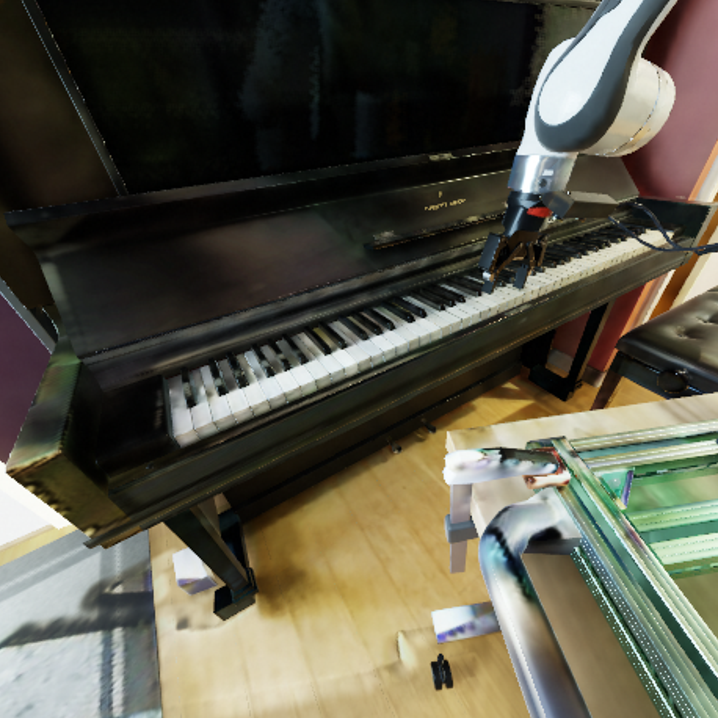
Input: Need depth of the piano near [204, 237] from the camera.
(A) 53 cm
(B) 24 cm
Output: (A) 53 cm
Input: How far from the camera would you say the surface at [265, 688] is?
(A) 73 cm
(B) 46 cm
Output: (A) 73 cm
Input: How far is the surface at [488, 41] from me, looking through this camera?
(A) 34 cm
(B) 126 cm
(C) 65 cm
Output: (C) 65 cm
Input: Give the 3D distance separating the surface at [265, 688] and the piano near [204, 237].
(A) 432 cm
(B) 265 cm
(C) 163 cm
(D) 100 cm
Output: (D) 100 cm
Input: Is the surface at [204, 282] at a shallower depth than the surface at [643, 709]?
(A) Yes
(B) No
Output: (B) No
